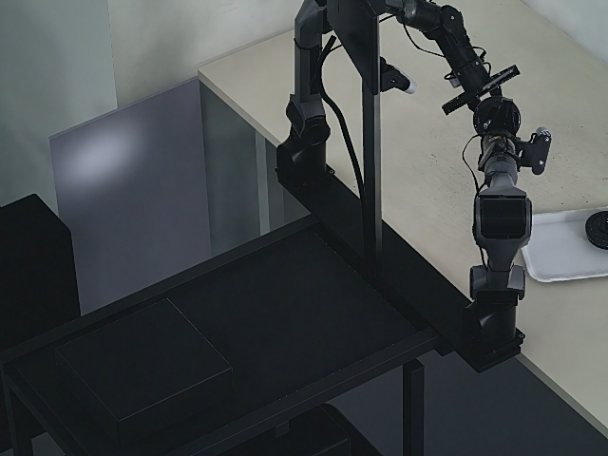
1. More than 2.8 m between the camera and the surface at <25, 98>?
yes
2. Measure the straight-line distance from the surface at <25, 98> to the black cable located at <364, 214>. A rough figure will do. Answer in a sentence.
distance from the surface at <25, 98> to the black cable located at <364, 214> is roughly 1.3 m
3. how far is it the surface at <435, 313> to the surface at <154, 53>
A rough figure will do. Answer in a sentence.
The distance from the surface at <435, 313> to the surface at <154, 53> is 1.0 m.
